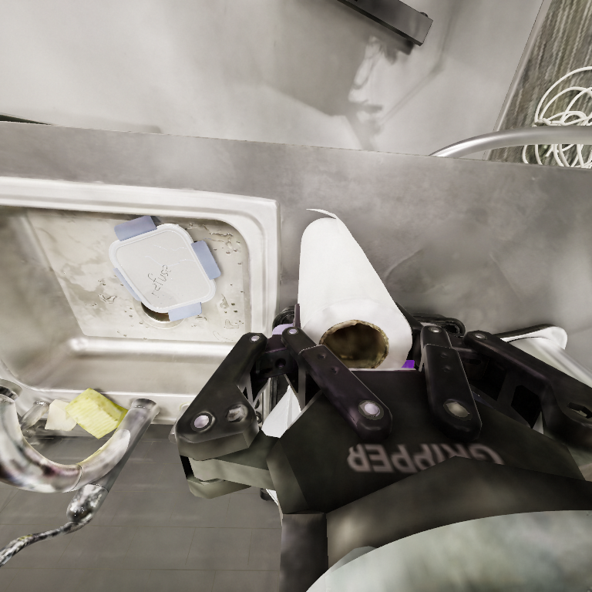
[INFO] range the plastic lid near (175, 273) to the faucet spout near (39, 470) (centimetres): 32.6
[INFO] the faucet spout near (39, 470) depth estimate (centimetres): 26.8
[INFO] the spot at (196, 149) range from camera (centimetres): 27.5
